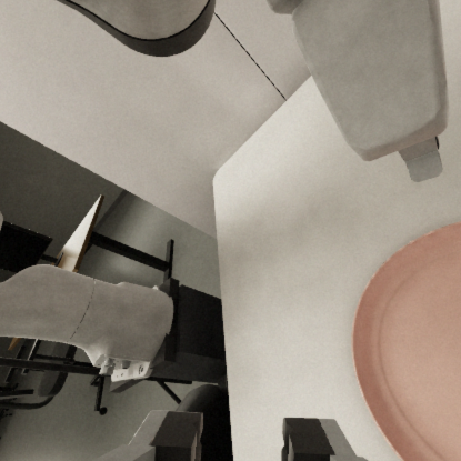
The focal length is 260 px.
<question>How far does the point at (400, 348) sit to either side of the jaws?</question>
<answer>133 mm right</answer>
<question>can u tell if the point at (140, 300) is left or right of gripper</question>
<answer>Left</answer>
<question>how much distance between gripper fingers and the point at (147, 299)</question>
<answer>449 mm</answer>
